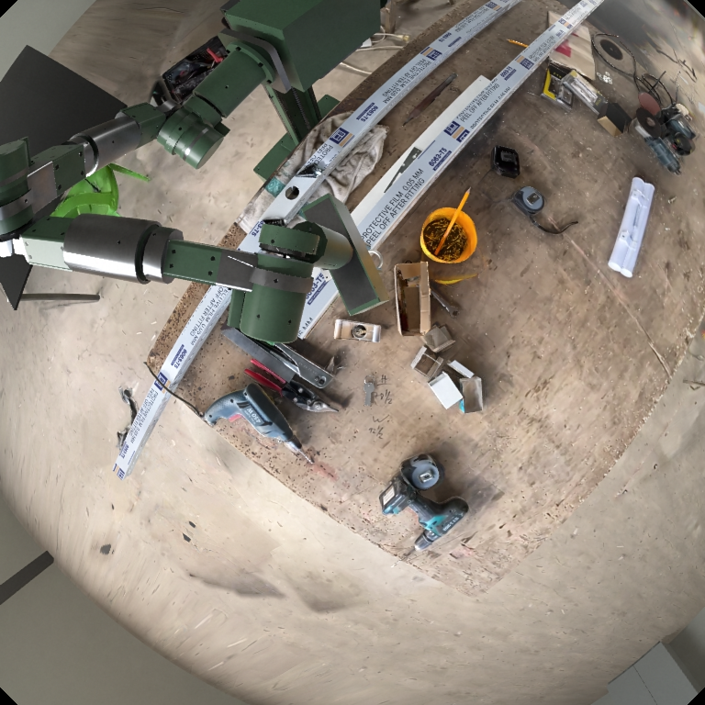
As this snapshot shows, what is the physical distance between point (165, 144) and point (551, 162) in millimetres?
883

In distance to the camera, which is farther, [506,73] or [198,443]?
[198,443]

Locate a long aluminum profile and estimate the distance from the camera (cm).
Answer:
[473,117], 56.8 cm

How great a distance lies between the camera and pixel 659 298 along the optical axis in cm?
66.4

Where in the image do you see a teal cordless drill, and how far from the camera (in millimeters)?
[436,520], 732 millimeters

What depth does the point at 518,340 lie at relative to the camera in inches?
28.31

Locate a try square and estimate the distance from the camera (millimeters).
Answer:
[273,365], 740 millimeters

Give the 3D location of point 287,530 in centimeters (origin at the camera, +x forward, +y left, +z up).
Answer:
(172.7, 37.4, -102.7)

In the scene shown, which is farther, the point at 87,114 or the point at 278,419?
the point at 87,114

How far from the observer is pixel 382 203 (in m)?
0.589

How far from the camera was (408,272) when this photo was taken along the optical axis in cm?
66.2

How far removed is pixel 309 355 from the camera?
757mm

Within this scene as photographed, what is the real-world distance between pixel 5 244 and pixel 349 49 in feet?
2.438

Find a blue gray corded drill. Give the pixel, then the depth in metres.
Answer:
[267,420], 0.708 metres

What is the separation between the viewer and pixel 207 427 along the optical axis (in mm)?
1694

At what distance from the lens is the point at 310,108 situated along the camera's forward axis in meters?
1.036

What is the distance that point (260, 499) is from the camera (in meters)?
1.718

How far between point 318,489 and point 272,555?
1.386 metres

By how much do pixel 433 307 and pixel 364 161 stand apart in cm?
37.9

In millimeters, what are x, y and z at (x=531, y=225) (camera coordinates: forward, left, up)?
(686, -431, 305)

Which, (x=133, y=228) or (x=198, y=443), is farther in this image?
(x=198, y=443)
